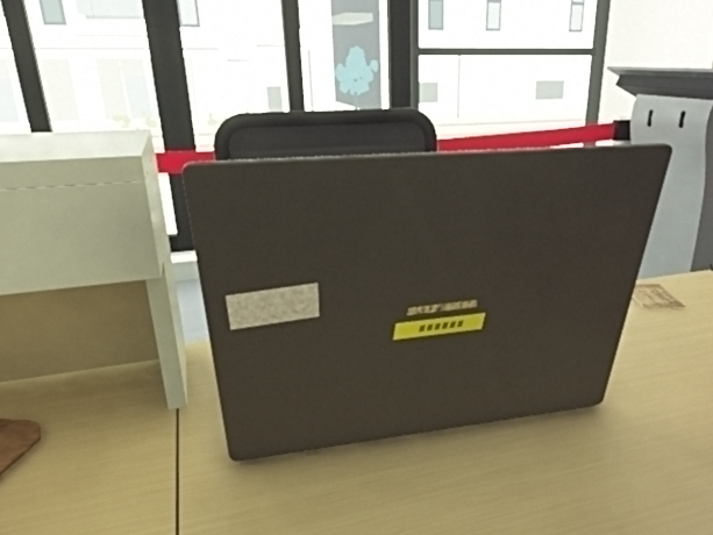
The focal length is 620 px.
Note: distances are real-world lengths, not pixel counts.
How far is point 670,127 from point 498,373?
1.170 metres

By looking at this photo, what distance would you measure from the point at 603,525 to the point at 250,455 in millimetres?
267

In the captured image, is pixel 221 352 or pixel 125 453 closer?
pixel 221 352

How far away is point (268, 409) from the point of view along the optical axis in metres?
0.465

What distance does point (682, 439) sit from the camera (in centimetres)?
48.4

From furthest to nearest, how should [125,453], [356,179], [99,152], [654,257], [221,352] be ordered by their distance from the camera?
[654,257] > [125,453] > [99,152] > [221,352] > [356,179]

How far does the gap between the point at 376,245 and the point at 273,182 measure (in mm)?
80

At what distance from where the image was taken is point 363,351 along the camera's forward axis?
17.89 inches

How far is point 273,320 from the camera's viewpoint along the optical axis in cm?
42.8

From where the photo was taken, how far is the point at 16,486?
18.94 inches

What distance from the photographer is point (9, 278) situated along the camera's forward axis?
1.515 feet

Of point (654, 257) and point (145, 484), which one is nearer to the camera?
point (145, 484)

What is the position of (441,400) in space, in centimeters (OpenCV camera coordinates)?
(7.0, 10.9, 49.3)

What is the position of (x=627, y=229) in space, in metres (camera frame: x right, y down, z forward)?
(0.202, -0.028, 0.442)

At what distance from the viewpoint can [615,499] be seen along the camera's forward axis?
1.379ft

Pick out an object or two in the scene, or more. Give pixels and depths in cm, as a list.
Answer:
- grey laptop (342, 344): 44.8 cm

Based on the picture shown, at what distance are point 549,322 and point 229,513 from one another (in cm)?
27.7

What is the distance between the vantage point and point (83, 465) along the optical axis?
501 millimetres
